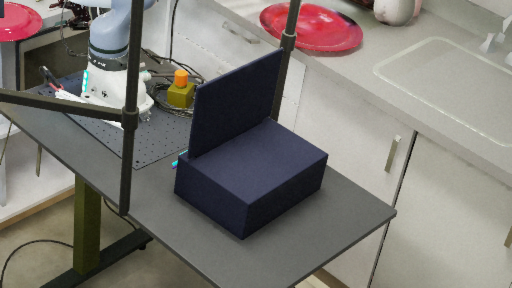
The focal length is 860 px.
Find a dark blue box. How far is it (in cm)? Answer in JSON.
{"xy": [276, 164], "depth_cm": 224.7}
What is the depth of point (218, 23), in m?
3.124
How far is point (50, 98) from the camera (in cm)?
202.8
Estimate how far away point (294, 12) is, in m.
2.305
